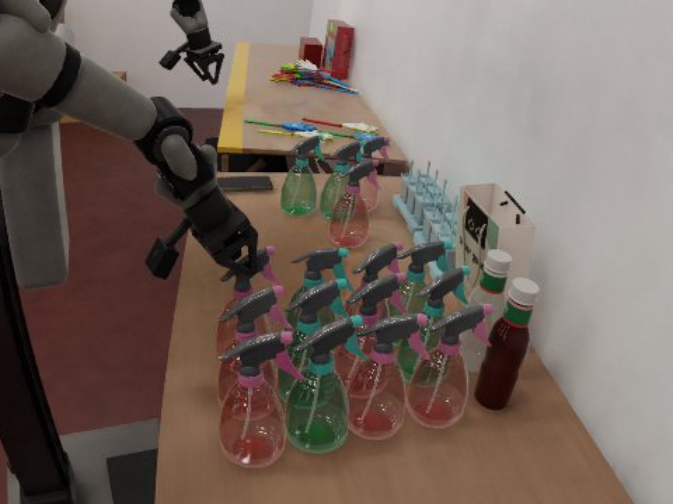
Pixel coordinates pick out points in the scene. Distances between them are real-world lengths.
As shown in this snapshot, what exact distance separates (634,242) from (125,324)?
6.353ft

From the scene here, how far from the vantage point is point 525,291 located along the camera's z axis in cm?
74.2

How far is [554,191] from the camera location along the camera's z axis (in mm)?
955

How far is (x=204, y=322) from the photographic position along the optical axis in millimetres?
975

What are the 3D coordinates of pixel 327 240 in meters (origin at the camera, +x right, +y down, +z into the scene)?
(-0.021, -0.027, 1.290)

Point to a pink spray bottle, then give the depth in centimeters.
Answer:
(382, 405), 72.7 centimeters

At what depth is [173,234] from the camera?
0.73m

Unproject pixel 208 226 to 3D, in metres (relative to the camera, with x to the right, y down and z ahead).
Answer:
(-0.167, -0.035, 0.735)

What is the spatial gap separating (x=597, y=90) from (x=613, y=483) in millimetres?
609

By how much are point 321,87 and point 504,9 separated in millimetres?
1563

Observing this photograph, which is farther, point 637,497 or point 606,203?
point 606,203

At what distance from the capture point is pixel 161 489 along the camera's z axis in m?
0.66

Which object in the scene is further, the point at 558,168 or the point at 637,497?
the point at 558,168

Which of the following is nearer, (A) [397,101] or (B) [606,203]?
(B) [606,203]

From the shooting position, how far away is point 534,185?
1025mm

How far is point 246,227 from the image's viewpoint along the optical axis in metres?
0.74

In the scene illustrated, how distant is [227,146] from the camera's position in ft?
5.77

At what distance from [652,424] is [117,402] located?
1.64m
